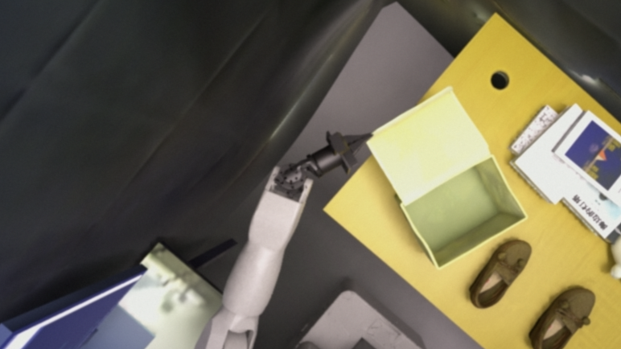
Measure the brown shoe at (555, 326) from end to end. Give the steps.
Actual size ≈ 23.4 cm
Edge pixels: (532, 348), (592, 292)
Size in pixels = √((592 − 532)² + (348 − 292)²) = 82 px
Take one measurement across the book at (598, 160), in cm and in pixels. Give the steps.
Actual size ≈ 15.4 cm
Edge pixels: (584, 179), (620, 135)
Size in pixels = √((620 − 584)² + (179 − 135)²) = 57 px
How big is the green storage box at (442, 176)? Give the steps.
Actual size ≈ 39.5 cm
Edge pixels: (405, 111), (482, 245)
Size in pixels = √((482 − 405)² + (245 − 111)²) = 155 px
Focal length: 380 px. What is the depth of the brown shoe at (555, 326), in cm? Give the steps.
Depth = focal length × actual size / size in pixels = 380 × 23.4 / 82 = 108.4 cm
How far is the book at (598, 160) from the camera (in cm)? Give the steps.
Depth = focal length × actual size / size in pixels = 380 × 15.4 / 57 = 102.7 cm
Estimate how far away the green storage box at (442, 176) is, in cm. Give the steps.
Depth = focal length × actual size / size in pixels = 380 × 39.5 / 155 = 96.8 cm
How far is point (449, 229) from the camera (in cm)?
112.0
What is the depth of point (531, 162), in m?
1.063
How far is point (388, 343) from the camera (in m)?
1.613
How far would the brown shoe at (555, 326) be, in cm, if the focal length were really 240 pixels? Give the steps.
Depth = focal length × actual size / size in pixels = 240 × 23.4 / 82 = 68.5 cm
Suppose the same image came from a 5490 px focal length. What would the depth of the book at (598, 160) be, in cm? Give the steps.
Depth = focal length × actual size / size in pixels = 5490 × 15.4 / 57 = 1483.3 cm
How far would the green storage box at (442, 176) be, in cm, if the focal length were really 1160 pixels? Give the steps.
Depth = focal length × actual size / size in pixels = 1160 × 39.5 / 155 = 295.6 cm
